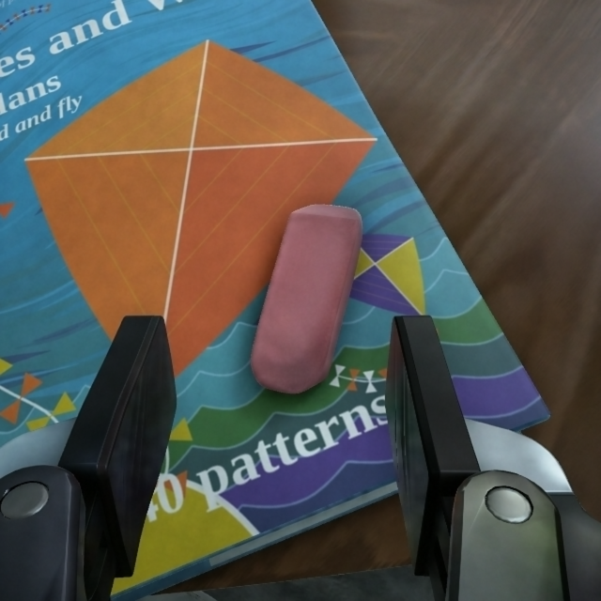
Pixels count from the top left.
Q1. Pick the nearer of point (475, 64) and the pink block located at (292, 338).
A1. the pink block located at (292, 338)

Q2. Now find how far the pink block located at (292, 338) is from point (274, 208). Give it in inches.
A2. 1.9 inches

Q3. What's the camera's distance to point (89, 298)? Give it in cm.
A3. 18.2 centimetres

